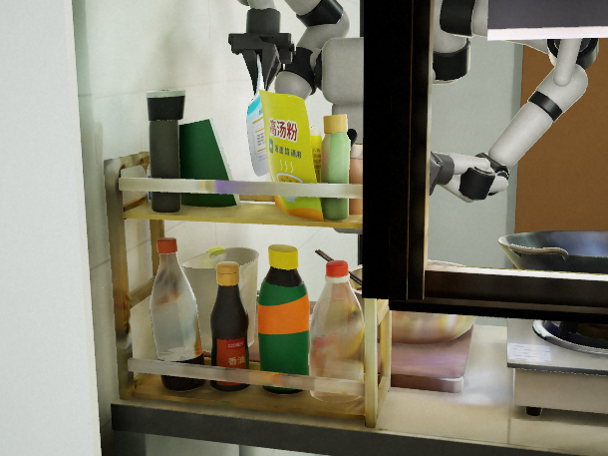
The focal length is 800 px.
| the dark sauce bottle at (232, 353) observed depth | 4.1 ft |
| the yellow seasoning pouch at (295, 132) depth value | 3.7 ft |
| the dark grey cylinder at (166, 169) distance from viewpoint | 3.9 ft |
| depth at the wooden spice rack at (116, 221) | 3.9 ft |
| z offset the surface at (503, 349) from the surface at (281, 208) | 0.8 ft |
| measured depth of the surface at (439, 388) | 4.2 ft |
